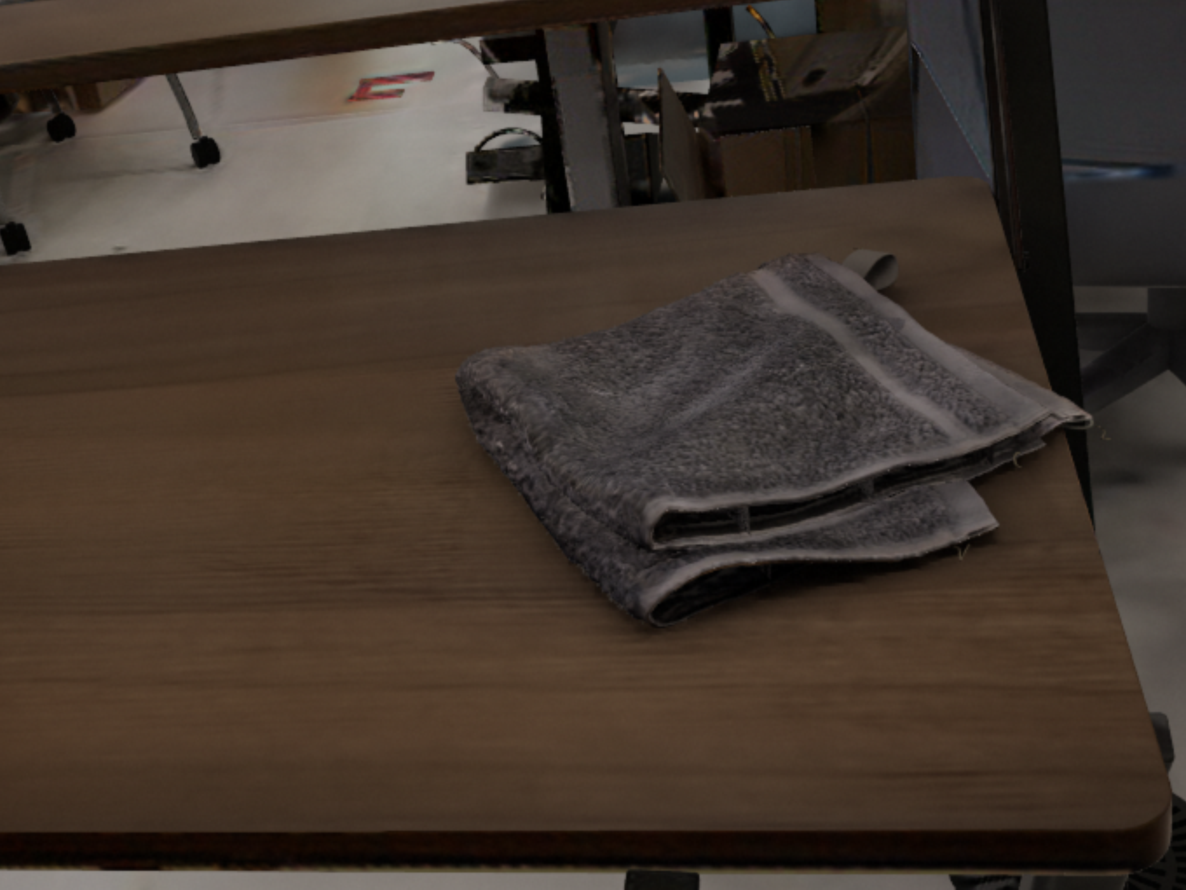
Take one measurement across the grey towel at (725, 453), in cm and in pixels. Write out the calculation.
Real size ≈ 19.1 cm
Edge pixels: (534, 513), (1002, 367)
Size in pixels = sqrt((1002 - 534)^2 + (513 - 367)^2) = 490 px
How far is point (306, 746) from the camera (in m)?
0.495
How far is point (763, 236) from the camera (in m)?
0.775
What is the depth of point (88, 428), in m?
0.717
